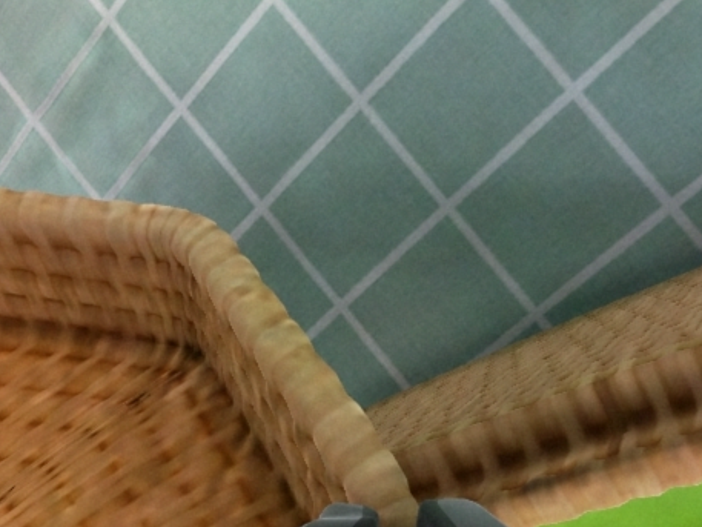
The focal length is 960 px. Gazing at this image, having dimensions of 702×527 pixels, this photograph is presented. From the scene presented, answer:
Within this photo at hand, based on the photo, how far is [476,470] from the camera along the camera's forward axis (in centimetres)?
15.3

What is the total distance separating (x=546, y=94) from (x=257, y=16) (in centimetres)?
8.9

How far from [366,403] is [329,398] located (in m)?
0.17

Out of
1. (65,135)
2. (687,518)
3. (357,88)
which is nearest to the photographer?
(687,518)

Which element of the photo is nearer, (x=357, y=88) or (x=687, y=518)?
(x=687, y=518)

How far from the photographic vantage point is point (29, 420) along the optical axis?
148mm

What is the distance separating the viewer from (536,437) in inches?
5.79

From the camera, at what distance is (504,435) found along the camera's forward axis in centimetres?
14.9

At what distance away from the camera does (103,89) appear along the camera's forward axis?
0.31 meters

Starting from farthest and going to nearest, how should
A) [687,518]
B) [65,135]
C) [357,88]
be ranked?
[65,135] → [357,88] → [687,518]

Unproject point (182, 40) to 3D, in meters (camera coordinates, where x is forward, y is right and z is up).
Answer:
(0.297, -0.051, 0.067)

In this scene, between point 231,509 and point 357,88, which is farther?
point 357,88

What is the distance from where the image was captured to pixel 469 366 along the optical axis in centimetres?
25.5

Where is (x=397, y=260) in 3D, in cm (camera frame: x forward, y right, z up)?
(27.7, 1.3, 0.1)

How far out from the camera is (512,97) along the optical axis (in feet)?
0.83

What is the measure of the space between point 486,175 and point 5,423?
152mm

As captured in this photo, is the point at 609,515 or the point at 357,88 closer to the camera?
the point at 609,515

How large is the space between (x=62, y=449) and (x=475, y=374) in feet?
0.36

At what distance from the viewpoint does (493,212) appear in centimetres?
26.1

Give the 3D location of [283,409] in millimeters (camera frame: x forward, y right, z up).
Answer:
(124, -9, -19)

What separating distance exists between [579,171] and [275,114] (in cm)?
9.3

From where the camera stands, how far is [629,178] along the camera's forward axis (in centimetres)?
24.3
